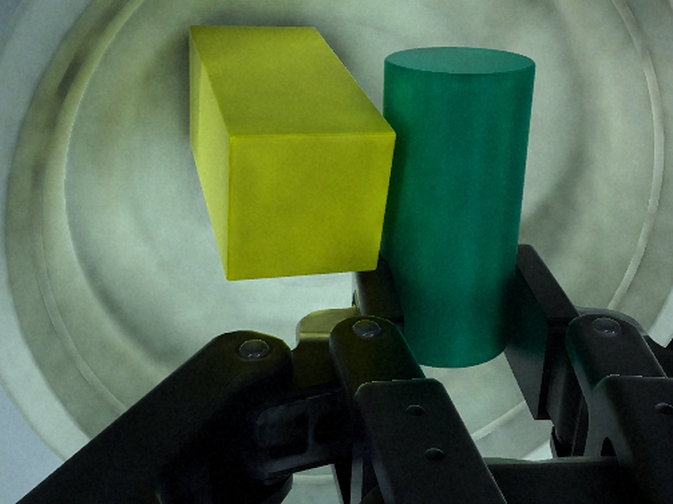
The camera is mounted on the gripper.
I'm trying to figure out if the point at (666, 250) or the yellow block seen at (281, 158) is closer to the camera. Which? The yellow block seen at (281, 158)
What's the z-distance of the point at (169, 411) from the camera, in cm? About 10.8 centimetres
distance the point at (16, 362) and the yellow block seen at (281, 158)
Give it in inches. About 2.5 inches
